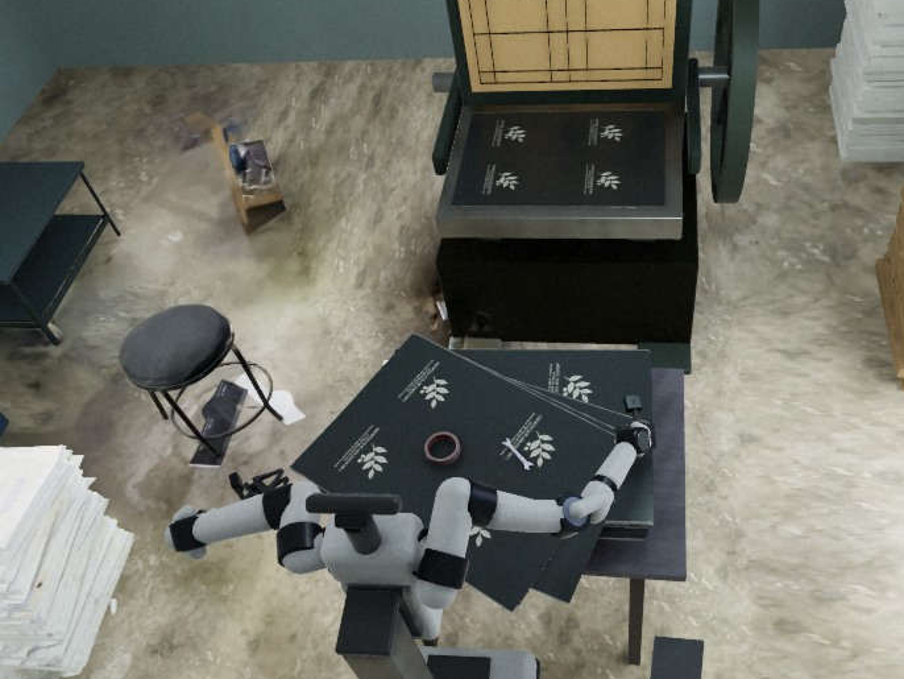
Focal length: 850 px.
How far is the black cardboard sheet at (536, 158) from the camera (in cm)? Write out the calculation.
True size ≈ 74.7 cm
Opposite edges: (462, 158), (665, 158)
Size in pixels = 665 - 462 = 203 px
Distance from the camera = focal length · true size / size in pixels = 850 · 74.7 / 203 = 312.8 cm
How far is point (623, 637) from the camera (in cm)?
283.6
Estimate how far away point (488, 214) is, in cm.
298.4
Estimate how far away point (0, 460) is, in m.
2.793
